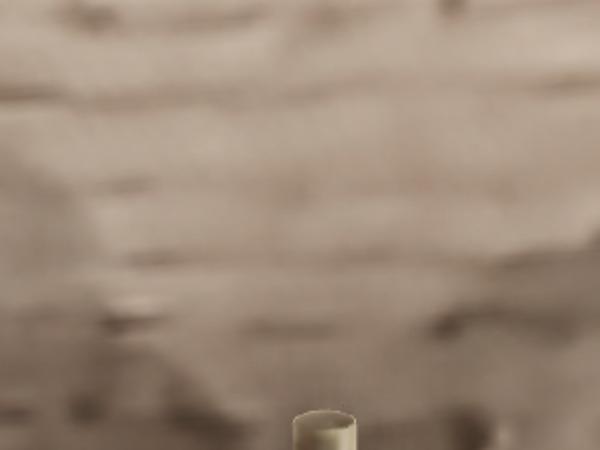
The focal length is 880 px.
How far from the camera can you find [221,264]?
3.64 inches

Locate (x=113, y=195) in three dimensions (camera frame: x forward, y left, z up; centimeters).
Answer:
(9.3, 1.9, 0.3)

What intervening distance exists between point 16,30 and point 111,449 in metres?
0.04

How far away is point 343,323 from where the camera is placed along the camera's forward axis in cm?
9.2

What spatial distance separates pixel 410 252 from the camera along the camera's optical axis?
0.09 m

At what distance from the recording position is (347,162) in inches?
3.61

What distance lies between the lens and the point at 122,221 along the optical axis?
0.09 meters

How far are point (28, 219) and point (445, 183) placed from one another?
0.04 metres

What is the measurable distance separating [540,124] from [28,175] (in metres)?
0.05

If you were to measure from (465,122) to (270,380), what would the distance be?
1.32 inches

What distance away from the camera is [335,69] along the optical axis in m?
0.09

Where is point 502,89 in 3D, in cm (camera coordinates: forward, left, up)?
(9.1, -2.1, 1.4)

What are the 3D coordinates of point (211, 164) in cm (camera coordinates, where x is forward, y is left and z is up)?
(9.2, 0.9, 0.6)

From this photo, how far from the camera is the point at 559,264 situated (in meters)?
0.09

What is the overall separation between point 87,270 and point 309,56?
3.2 centimetres

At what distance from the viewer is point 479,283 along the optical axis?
92mm

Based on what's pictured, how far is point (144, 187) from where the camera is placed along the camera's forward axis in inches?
3.64
